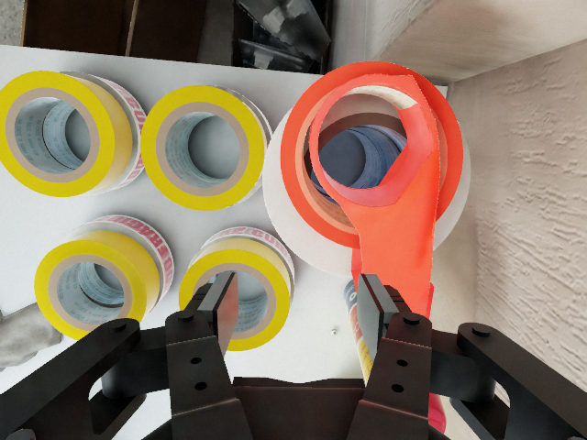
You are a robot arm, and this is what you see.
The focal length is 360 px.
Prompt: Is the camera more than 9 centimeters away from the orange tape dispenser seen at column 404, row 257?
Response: yes

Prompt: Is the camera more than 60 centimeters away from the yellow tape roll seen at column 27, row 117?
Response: no

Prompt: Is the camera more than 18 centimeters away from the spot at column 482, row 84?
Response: yes

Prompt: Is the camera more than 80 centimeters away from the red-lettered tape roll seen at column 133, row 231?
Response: no

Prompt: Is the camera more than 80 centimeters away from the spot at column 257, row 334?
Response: no

